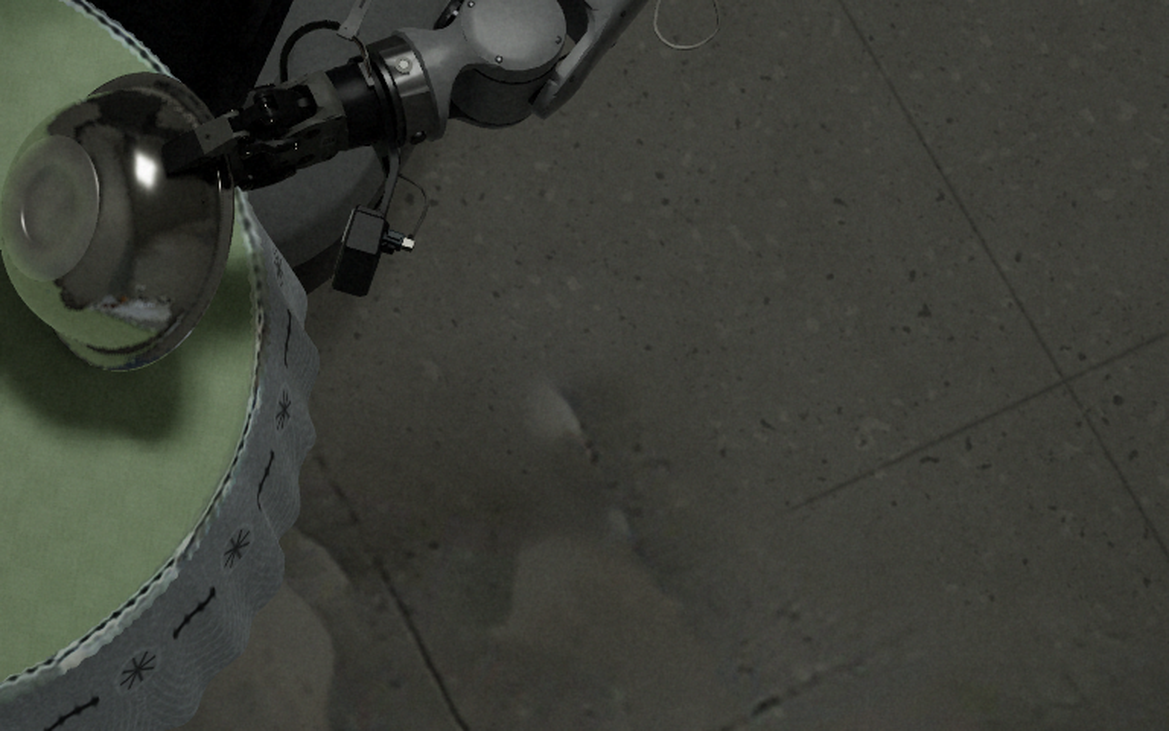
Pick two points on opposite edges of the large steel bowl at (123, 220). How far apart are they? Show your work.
Actual span ≈ 18.0 cm
Opposite edges: (61, 106), (187, 336)
Span in the image = √((187 − 61)² + (336 − 106)²) = 262 px
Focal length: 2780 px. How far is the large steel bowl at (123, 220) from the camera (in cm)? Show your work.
Distance from the camera = focal length × actual span / span in the image = 2780 × 18.0 / 262 = 191.0 cm
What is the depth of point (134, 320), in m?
1.90
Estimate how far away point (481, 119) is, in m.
1.98
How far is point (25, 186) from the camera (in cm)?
191.5
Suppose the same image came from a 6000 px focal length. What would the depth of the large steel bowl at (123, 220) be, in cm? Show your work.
Distance from the camera = focal length × actual span / span in the image = 6000 × 18.0 / 262 = 412.2 cm
